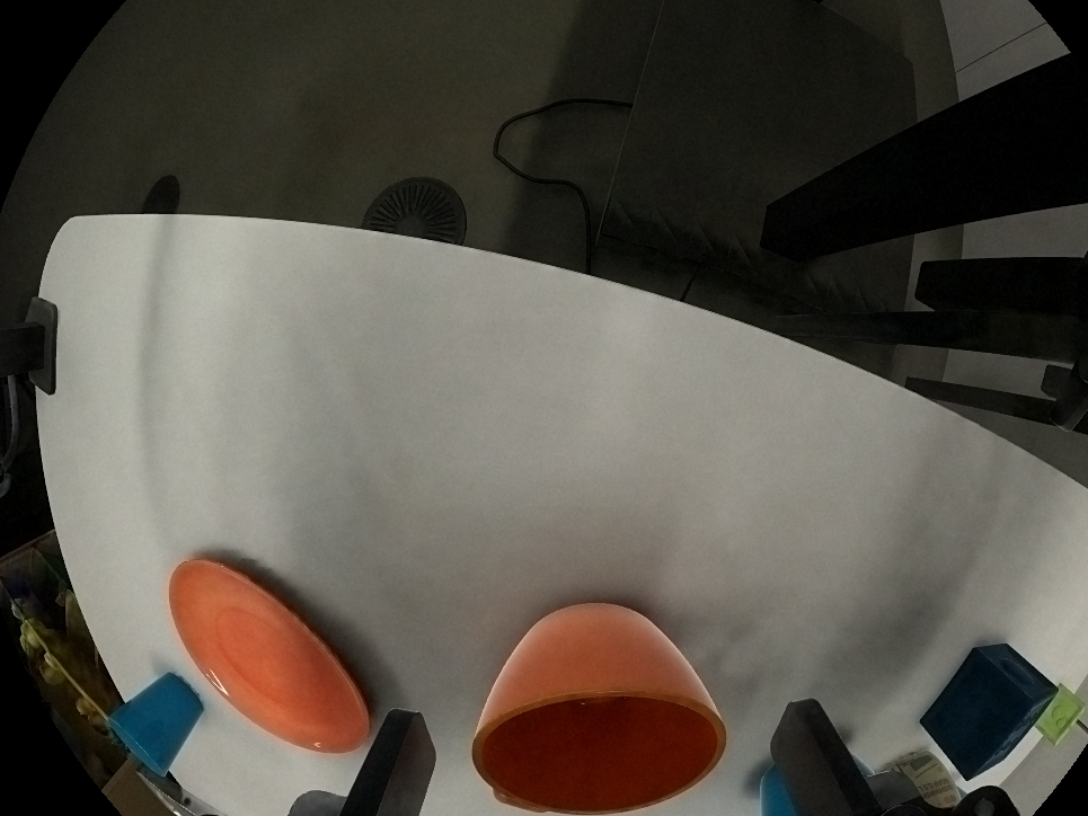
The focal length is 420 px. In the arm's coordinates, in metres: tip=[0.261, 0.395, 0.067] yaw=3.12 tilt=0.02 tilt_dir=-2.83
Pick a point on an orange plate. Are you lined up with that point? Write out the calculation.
Orange plate: pixel (276, 641)
Going straight down, the gripper lands at: (599, 652)
Gap right in the image: about -0.114 m
Gap up in the image: about -0.012 m, ignoring height (the point only appears above the landing spot because of the viewpoint)
Image right, in the arm's axes = (cos(yaw), sin(yaw)) = (cos(3.12), sin(3.12)) = (-1.000, 0.022)
Image up, in the arm's axes = (-sin(yaw), cos(yaw)) = (-0.022, -1.000)
Move = gap right * image right + gap up * image up = -0.114 * (-1.000, 0.022) + (-0.012) * (-0.022, -1.000) = (0.114, 0.009) m
New position = tip + move = (0.261, 0.395) + (0.114, 0.009) = (0.375, 0.404) m
Distance to move = sqrt(0.114^2 + 0.009^2) = 0.114 m
Lined up (within 0.02 m)? 0.114 >= 0.02, so no
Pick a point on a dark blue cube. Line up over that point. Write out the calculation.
Dark blue cube: pixel (948, 704)
Going straight down, the gripper lands at: (599, 652)
Gap right in the image: about 0.194 m
Gap up in the image: about -0.089 m
Image right, in the arm's axes = (cos(yaw), sin(yaw)) = (cos(3.12), sin(3.12)) = (-1.000, 0.022)
Image up, in the arm's axes = (-sin(yaw), cos(yaw)) = (-0.022, -1.000)
Move = gap right * image right + gap up * image up = 0.194 * (-1.000, 0.022) + (-0.089) * (-0.022, -1.000) = (-0.192, 0.093) m
New position = tip + move = (0.261, 0.395) + (-0.192, 0.093) = (0.069, 0.488) m
Distance to move = sqrt((-0.192)^2 + 0.093^2) = 0.213 m
Already lined up (within 0.02 m)? 0.213 >= 0.02, so no
